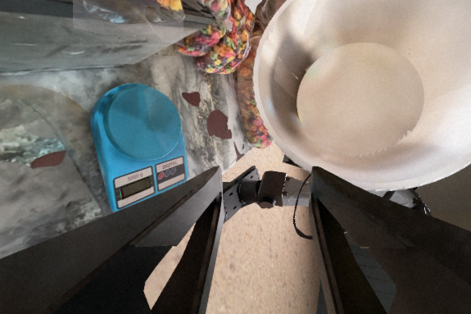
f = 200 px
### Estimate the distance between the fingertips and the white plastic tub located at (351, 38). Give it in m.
0.12

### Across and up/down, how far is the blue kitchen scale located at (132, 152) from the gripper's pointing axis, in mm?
left 208 / down 104

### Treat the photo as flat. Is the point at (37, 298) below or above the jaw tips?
below

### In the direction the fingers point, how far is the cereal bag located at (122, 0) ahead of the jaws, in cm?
12

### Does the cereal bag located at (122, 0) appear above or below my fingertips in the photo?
above

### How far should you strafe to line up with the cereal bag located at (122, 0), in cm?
left 11

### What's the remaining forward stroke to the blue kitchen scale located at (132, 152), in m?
0.21

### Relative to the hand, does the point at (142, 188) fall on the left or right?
left

